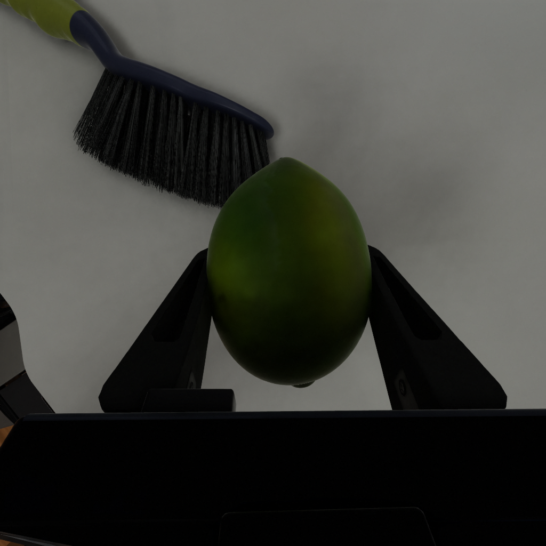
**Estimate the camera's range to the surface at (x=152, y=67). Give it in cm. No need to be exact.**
19 centimeters

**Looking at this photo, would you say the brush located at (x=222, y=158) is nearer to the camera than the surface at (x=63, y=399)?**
yep

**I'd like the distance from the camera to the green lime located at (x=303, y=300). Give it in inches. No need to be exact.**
3 inches

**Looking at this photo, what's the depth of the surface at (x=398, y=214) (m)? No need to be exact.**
0.24 meters

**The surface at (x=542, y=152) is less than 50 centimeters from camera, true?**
yep

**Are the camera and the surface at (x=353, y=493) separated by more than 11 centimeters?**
nope

